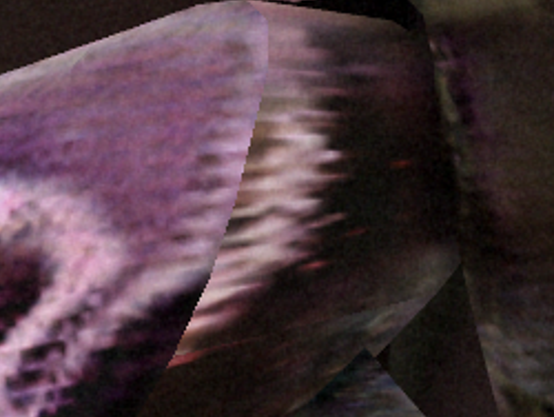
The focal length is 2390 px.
| lens-to-point (537, 320) distance | 371 mm |
| point (264, 105) range from camera | 308 mm |
| point (264, 105) / point (537, 320) distance | 82 mm |
| distance from camera to point (171, 127) | 299 mm |
| point (56, 256) or point (377, 296) farther away | point (377, 296) |
| camera depth of point (43, 41) | 410 mm |
| distance from point (193, 389) to point (377, 296) | 75 mm |
